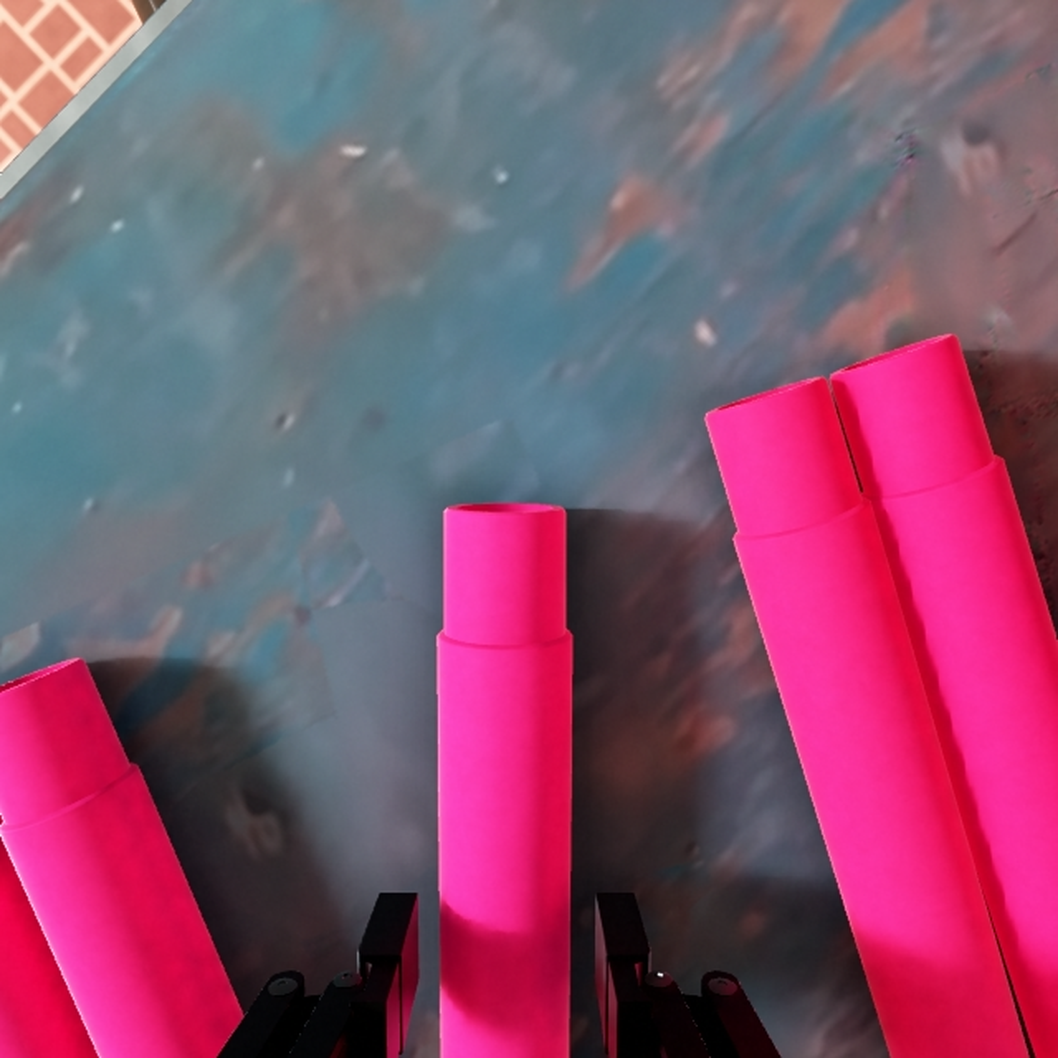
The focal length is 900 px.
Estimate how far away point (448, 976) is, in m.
0.172
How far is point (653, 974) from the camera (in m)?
0.148
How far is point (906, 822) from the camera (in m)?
0.163
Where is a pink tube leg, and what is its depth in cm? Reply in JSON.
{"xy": [488, 794], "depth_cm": 16.3}
